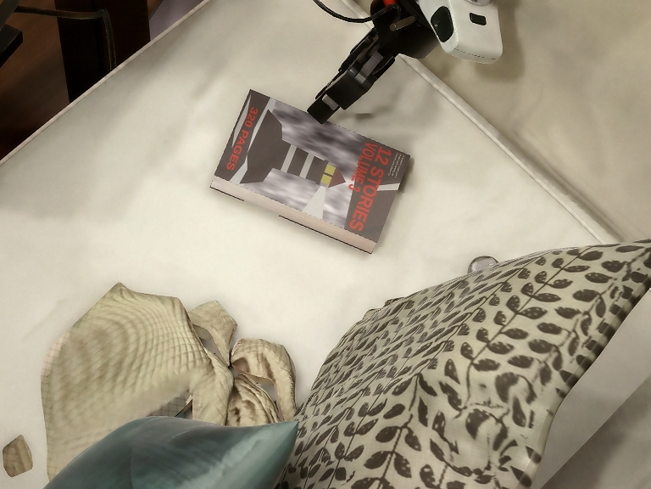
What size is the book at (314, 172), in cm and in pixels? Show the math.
True size ≈ 17.1 cm
Edges: (229, 137), (391, 205)
Size in the image = √((391 - 229)² + (205 - 137)²) = 176 px
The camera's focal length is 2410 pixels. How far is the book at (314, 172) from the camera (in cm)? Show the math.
Depth = focal length · true size / size in the image = 2410 · 17.1 / 176 = 234.2 cm
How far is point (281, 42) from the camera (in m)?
2.45
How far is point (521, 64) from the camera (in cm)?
238.6
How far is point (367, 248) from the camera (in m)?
2.36
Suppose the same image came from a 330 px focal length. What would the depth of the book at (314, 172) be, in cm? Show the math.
Depth = focal length · true size / size in the image = 330 · 17.1 / 176 = 32.1 cm
